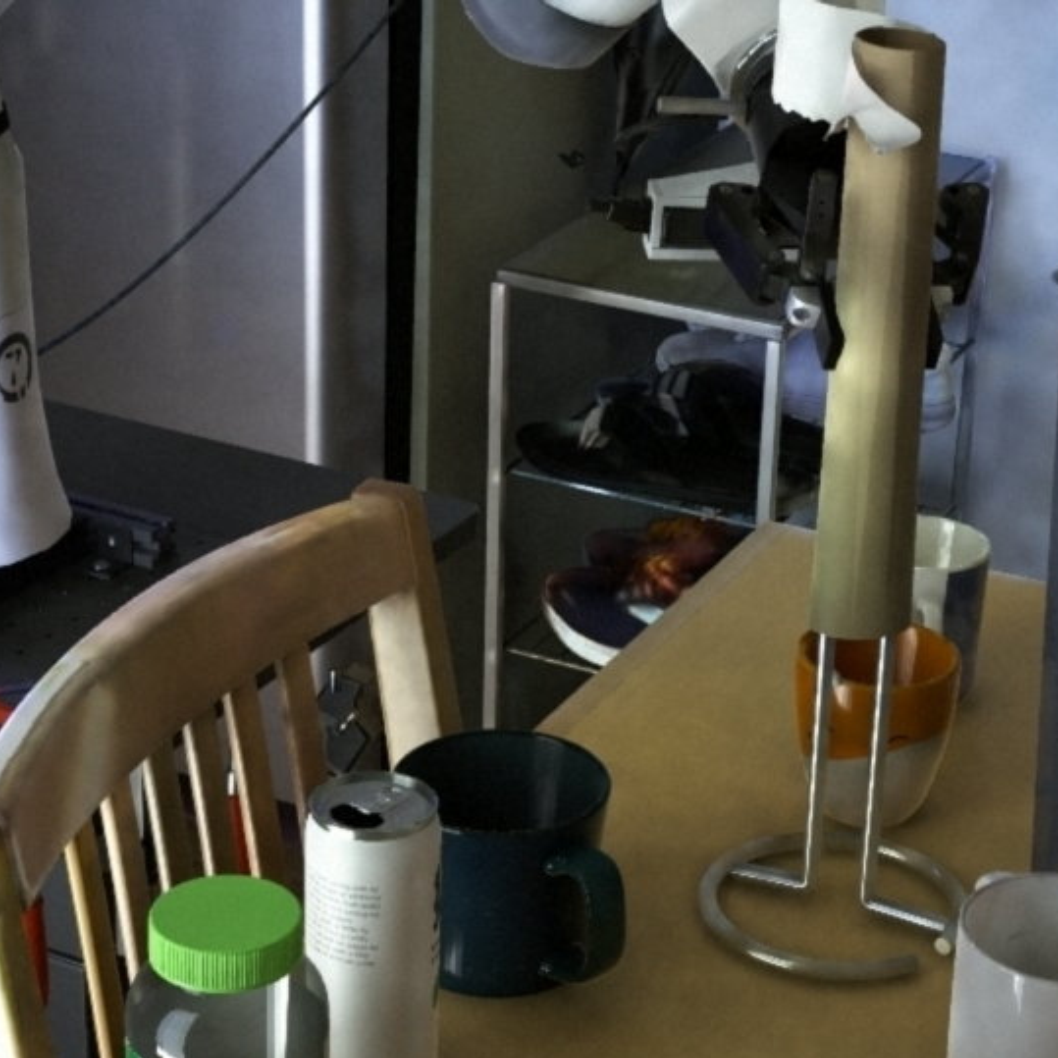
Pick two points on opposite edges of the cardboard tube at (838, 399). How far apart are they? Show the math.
True size ≈ 28.8 cm
Endpoints: (824, 635), (862, 12)
Size in pixels = √((862 - 824)² + (635 - 12)²) = 624 px
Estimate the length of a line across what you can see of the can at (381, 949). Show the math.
True size ≈ 5.7 cm
Endpoints: (306, 949), (439, 949)
Size in pixels = 439 - 306 = 133 px
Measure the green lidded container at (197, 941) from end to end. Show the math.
True size ≈ 5.9 cm
Endpoints: (149, 934), (304, 934)
Size in pixels = 304 - 149 = 155 px
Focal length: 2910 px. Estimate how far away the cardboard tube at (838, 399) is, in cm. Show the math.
Depth = focal length · true size / size in pixels = 2910 · 28.8 / 624 = 134.3 cm
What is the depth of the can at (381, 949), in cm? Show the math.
Depth = focal length · true size / size in pixels = 2910 · 5.7 / 133 = 124.7 cm
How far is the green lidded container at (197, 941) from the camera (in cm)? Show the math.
Depth = focal length · true size / size in pixels = 2910 · 5.9 / 155 = 110.8 cm
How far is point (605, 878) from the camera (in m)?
1.329
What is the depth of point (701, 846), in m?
1.506
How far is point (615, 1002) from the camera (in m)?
1.369
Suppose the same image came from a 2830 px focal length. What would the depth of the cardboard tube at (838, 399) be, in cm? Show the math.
Depth = focal length · true size / size in pixels = 2830 · 28.8 / 624 = 130.6 cm
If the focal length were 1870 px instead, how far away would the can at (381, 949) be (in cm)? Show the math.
Depth = focal length · true size / size in pixels = 1870 · 5.7 / 133 = 80.1 cm
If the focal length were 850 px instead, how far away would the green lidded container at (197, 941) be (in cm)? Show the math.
Depth = focal length · true size / size in pixels = 850 · 5.9 / 155 = 32.4 cm
